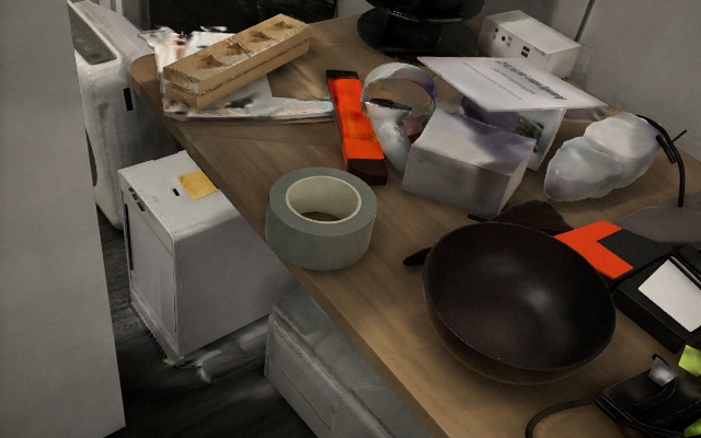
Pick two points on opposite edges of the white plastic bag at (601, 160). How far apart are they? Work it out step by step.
Physical span ≈ 7.8 cm
Edge pixels: (583, 134), (619, 187)
Span in pixels = √((619 − 583)² + (187 − 134)²) = 64 px
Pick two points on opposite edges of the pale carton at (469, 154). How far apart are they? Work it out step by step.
Physical span ≈ 10.6 cm
Edge pixels: (452, 206), (480, 123)
Span in pixels = √((480 − 452)² + (206 − 123)²) = 88 px
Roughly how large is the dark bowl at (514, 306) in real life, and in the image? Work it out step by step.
Physical span ≈ 17.5 cm
Edge pixels: (424, 303), (614, 303)
Span in pixels = 614 − 424 = 190 px
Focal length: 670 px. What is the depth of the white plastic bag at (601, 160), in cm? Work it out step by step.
Depth = focal length × physical span ÷ span in pixels = 670 × 7.8 ÷ 64 = 81.7 cm
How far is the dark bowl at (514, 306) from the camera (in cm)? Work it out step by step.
Depth = focal length × physical span ÷ span in pixels = 670 × 17.5 ÷ 190 = 61.7 cm
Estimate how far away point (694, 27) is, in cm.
91.6
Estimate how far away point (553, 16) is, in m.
1.090
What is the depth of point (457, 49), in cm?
105.3
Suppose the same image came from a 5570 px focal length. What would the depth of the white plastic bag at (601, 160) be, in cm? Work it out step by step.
Depth = focal length × physical span ÷ span in pixels = 5570 × 7.8 ÷ 64 = 678.8 cm
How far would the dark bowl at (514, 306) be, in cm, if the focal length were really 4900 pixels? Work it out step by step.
Depth = focal length × physical span ÷ span in pixels = 4900 × 17.5 ÷ 190 = 451.3 cm
